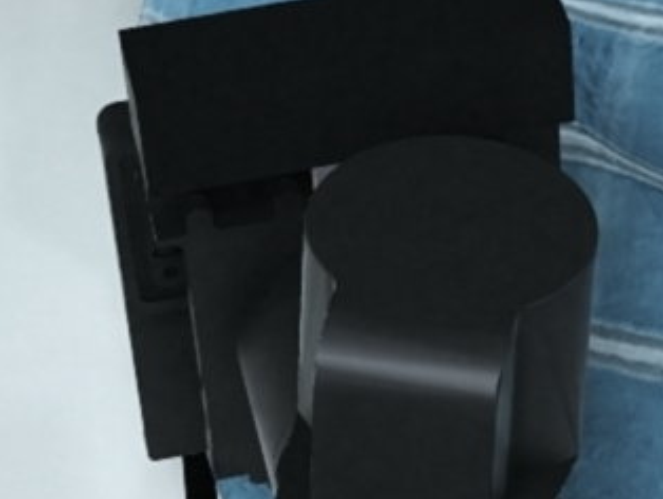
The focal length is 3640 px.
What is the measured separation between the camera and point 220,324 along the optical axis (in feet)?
2.67

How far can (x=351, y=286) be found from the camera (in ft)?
2.25

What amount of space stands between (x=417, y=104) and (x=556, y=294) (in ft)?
0.24

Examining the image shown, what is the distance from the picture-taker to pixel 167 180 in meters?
0.75

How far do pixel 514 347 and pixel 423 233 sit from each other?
31 mm

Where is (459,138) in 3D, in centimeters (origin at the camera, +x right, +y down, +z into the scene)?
(2.5, -2.2, 72.4)

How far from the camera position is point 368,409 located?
0.68m

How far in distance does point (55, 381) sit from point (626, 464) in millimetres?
158

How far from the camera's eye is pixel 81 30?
1056mm

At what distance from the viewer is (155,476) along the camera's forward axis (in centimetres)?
97.9

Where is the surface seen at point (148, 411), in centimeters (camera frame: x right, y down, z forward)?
(-4.3, 3.8, 85.8)

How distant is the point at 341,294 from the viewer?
2.249 feet

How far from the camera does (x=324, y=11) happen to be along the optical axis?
75.0cm

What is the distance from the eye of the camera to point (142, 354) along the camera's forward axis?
846 millimetres

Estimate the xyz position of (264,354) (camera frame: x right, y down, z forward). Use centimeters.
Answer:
(-1.5, 2.3, 79.5)

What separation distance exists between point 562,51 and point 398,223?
64 millimetres
